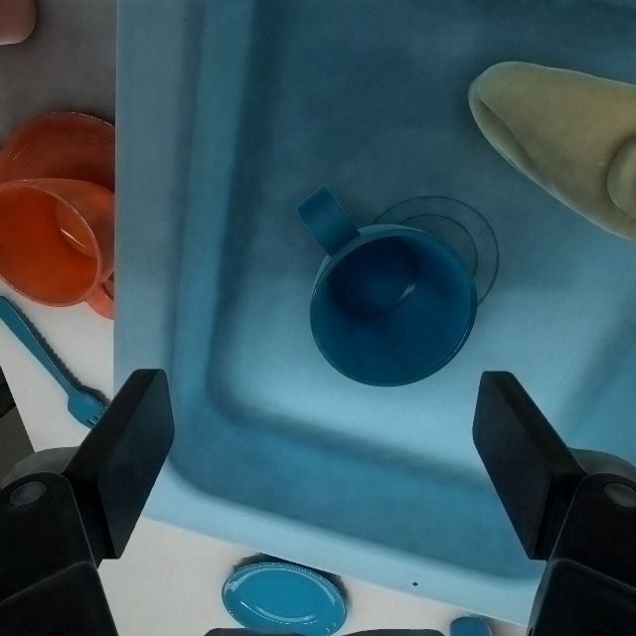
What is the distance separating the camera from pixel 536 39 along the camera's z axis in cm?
15.2

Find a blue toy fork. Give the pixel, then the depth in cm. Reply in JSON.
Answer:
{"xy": [79, 403], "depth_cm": 30.0}

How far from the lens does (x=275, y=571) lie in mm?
353

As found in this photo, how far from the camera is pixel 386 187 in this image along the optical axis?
0.18 m

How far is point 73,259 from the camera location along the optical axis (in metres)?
0.24

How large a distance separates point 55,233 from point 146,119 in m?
0.15

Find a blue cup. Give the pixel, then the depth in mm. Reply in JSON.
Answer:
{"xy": [390, 323], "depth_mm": 200}

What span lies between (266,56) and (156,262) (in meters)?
0.08

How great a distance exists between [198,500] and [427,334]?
0.12m

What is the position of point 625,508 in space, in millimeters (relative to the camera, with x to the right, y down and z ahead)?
(46, 29, 70)

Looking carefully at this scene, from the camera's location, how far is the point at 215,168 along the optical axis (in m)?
0.15

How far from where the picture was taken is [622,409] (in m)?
0.18

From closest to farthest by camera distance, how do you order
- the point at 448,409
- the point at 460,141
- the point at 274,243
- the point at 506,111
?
the point at 506,111 < the point at 460,141 < the point at 274,243 < the point at 448,409

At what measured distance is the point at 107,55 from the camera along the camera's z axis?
0.21 m

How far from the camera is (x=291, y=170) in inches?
7.16

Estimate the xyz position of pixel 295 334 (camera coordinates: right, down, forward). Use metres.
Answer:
(-0.010, 0.008, 0.216)

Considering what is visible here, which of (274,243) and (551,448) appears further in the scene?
(274,243)

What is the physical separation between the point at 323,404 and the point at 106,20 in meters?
0.20

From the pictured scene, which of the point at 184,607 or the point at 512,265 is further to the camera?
the point at 184,607
